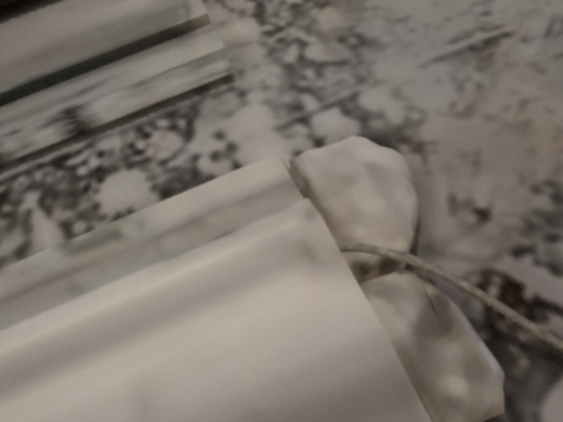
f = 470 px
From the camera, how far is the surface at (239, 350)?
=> About 0.10 meters.
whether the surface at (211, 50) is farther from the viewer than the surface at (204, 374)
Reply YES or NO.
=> YES.
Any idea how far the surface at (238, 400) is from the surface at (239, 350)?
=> About 0.01 meters.
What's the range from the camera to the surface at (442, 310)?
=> About 0.11 meters.
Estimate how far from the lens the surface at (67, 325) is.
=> About 0.11 meters.
